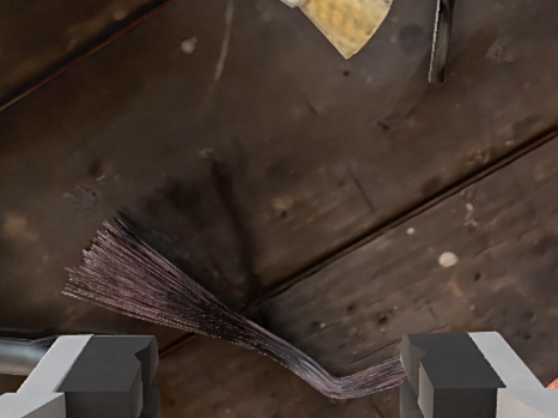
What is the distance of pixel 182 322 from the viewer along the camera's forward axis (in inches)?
11.38

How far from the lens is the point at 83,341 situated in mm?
86

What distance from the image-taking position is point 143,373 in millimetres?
85

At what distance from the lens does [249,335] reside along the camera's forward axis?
296 millimetres

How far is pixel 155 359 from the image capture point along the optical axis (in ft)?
0.295

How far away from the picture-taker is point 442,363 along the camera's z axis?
8.0cm
